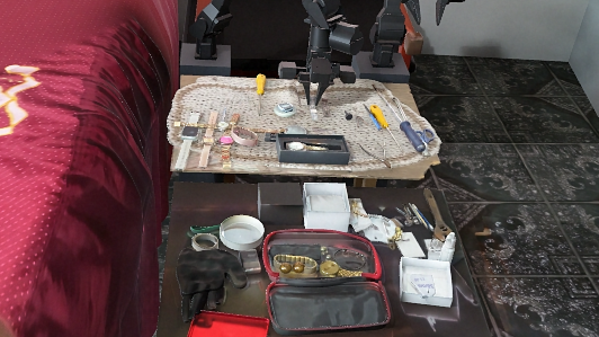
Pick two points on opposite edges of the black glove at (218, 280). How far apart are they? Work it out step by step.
True size: about 13.1 cm
Edges: (180, 286), (246, 277)
Size in the image = sqrt((246 - 180)^2 + (286 - 277)^2) = 67 px
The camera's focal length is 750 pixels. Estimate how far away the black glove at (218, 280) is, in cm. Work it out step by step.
Depth = focal length * true size / size in the image = 750 * 13.1 / 67 = 146.6 cm
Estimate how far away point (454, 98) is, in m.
3.10
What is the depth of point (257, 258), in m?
1.51
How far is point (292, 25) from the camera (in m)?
2.70
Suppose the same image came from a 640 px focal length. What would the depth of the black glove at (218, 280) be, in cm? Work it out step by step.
Depth = focal length * true size / size in the image = 640 * 13.1 / 67 = 125.1 cm
